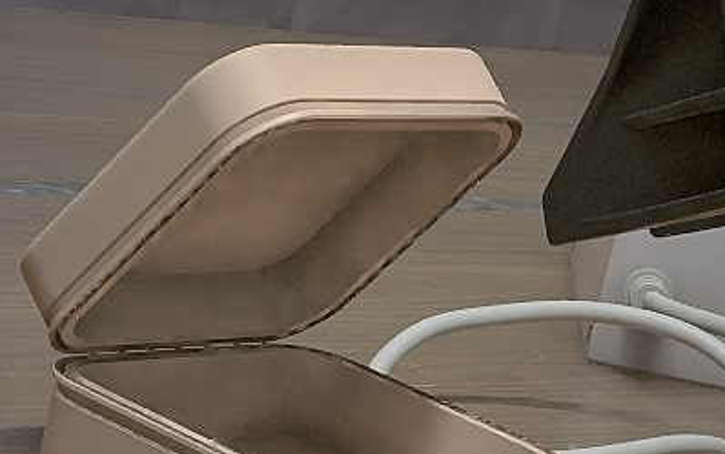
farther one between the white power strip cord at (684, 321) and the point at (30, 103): point at (30, 103)
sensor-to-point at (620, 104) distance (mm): 825
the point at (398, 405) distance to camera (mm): 914
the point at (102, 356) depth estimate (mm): 886
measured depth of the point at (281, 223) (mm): 916
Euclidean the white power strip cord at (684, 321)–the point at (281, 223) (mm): 183
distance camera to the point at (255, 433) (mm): 928
